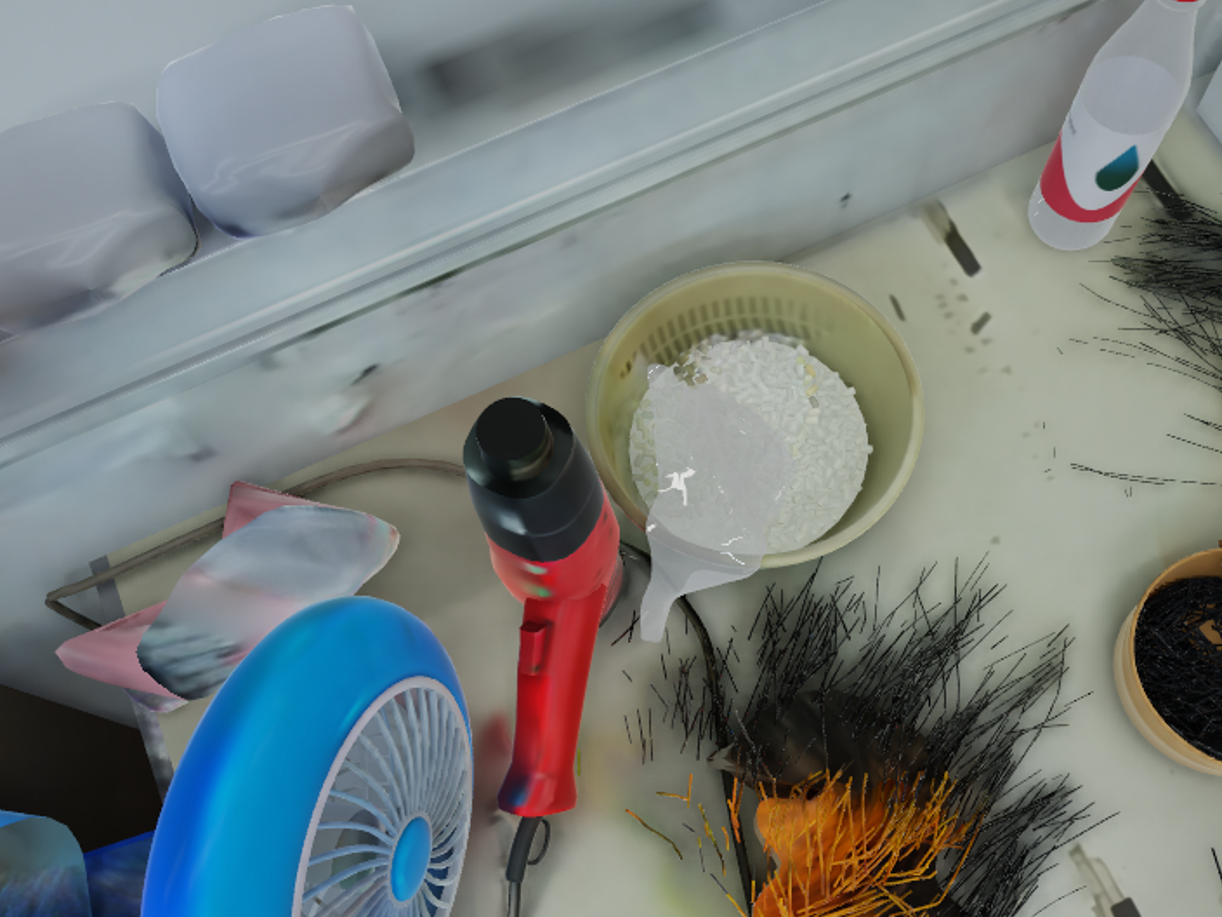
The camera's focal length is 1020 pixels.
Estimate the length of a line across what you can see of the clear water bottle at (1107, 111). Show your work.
Actual span: about 6.1 cm
Opposite edges: (1076, 97), (1164, 136)
Span in the image = sqrt((1164 - 1076)^2 + (136 - 97)^2) = 96 px
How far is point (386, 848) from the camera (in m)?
0.497
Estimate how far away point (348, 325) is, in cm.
62.5
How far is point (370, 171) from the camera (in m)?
0.513
